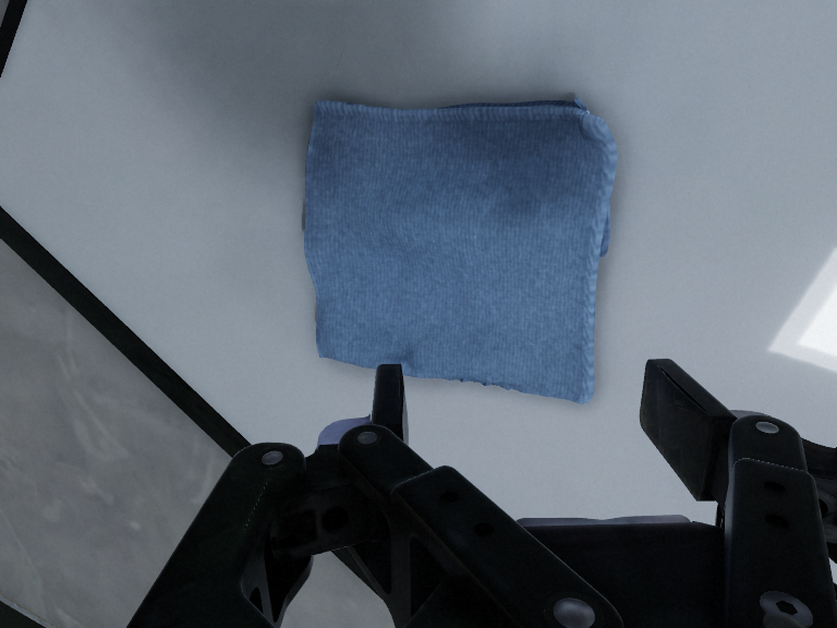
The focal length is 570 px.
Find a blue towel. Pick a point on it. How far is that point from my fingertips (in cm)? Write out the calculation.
Where the fingertips would meet: at (518, 380), depth ≈ 17.0 cm
Blue towel: at (502, 244), depth ≈ 27.1 cm
Forward = object depth - fingertip depth = 27.1 - 17.0 = 10.1 cm
Right of the fingertips ≈ 1.1 cm
Down from the fingertips ≈ -5.3 cm
Straight-line distance = √(forward² + right² + down²) = √(10.1² + 1.1² + (-5.3)²) = 11.5 cm
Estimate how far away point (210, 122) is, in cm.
31.7
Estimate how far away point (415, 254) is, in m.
0.293
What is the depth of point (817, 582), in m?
0.073
